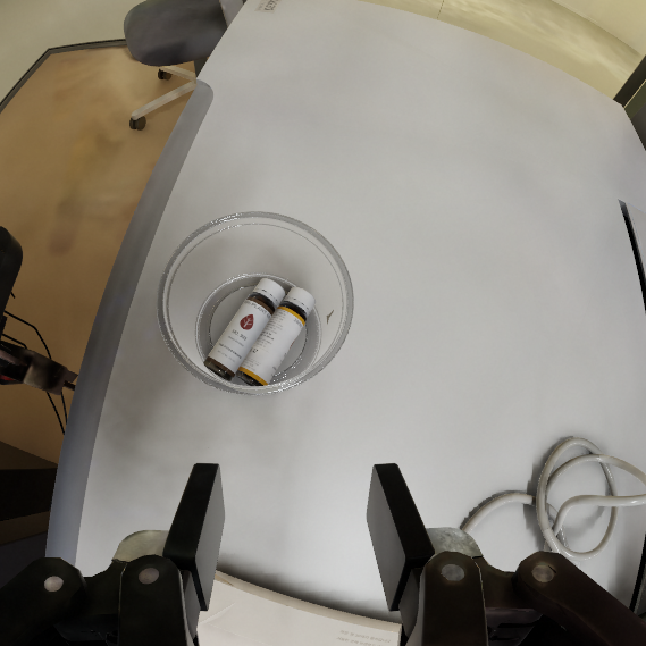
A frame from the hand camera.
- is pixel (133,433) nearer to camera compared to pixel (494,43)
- yes
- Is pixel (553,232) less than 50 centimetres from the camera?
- yes
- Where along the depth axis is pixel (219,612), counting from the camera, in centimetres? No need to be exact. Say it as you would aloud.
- nineteen centimetres
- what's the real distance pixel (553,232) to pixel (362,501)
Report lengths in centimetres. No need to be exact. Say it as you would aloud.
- thirty-five centimetres
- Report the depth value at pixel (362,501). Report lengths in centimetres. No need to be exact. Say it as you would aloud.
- twenty-six centimetres
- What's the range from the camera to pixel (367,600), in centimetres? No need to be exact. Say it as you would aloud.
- twenty-three centimetres
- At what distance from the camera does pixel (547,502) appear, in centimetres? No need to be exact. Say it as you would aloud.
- twenty-eight centimetres
